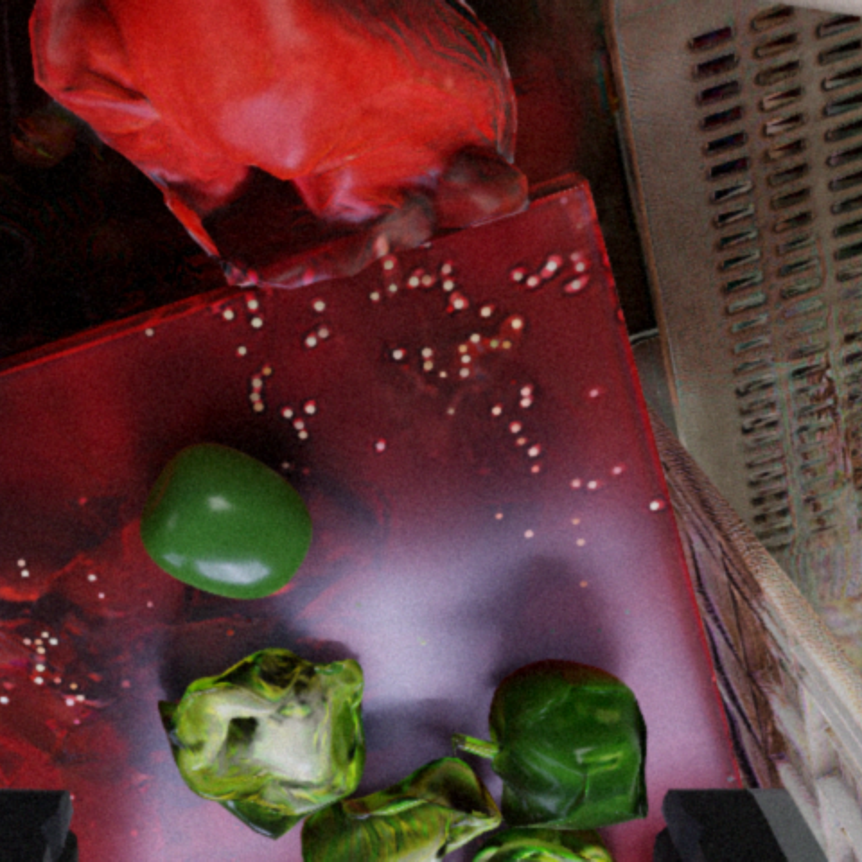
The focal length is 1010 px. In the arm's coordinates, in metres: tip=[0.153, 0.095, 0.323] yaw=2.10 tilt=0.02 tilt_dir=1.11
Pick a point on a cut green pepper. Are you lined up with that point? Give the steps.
Cut green pepper: at (248, 756)
Spot straight below the gripper: (318, 216)
Offset right in the image ~ -0.034 m
Offset up in the image ~ -0.248 m
Image right, in the arm's axes = (cos(yaw), sin(yaw)) = (cos(2.10), sin(2.10)) = (-0.505, 0.863)
Image up, in the arm's axes = (-sin(yaw), cos(yaw)) = (-0.863, -0.505)
Move = offset right * image right + offset up * image up = -0.034 * (-0.505, 0.863) + (-0.248) * (-0.863, -0.505) = (0.231, 0.096) m
Goal = tip + move = (0.153, 0.095) + (0.231, 0.096) = (0.384, 0.191) m
Length of the move = sqrt(0.231**2 + 0.096**2) = 0.250 m
Lined up (within 0.02 m)? 0.250 >= 0.02, so no
